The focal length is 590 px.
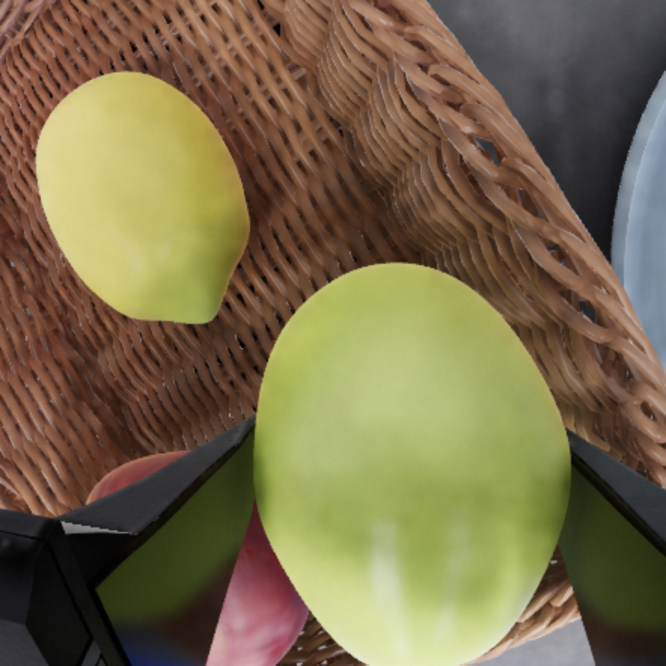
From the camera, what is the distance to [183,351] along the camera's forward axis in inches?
7.73

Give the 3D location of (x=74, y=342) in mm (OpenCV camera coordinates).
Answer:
(-99, 4, 211)

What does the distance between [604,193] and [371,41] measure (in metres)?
0.09

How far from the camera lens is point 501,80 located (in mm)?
164

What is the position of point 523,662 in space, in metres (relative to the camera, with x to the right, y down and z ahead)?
(0.073, 0.135, 0.204)

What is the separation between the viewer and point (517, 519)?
92 millimetres

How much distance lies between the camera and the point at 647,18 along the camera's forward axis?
5.76 inches

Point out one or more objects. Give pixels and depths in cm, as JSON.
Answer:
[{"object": "green fruit", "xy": [356, 451], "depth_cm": 9.3}, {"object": "yellow lemon", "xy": [169, 202], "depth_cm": 13.4}]

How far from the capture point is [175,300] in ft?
0.48

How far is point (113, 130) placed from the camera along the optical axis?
0.435ft

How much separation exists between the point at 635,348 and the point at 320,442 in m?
0.07

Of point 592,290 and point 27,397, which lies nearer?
point 592,290

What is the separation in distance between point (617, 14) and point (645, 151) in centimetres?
5.2

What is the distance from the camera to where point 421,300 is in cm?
10.4

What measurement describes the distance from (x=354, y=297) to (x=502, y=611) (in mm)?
65

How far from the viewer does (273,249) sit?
17.7 cm

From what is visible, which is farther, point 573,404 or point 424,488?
point 573,404

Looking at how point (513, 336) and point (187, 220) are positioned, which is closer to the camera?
point (513, 336)
